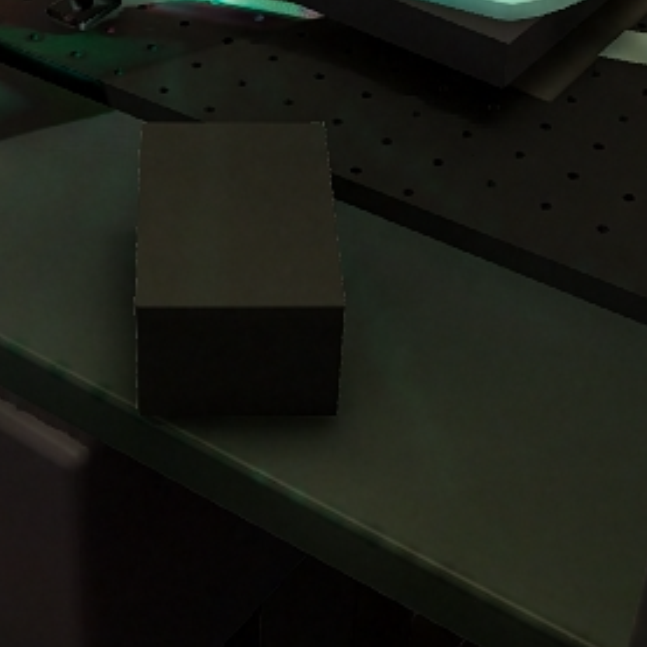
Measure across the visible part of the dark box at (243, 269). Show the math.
Physical size ≈ 7.3 cm
Edge pixels: (135, 269), (340, 269)
Size in pixels = 340 − 135 = 205 px
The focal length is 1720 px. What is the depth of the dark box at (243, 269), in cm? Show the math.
Depth = focal length × physical size / size in pixels = 1720 × 7.3 / 205 = 61.2 cm
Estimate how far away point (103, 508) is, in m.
0.671
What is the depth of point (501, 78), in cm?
74.0
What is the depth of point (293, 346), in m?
0.605
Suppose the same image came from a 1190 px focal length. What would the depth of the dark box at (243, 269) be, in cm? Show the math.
Depth = focal length × physical size / size in pixels = 1190 × 7.3 / 205 = 42.4 cm
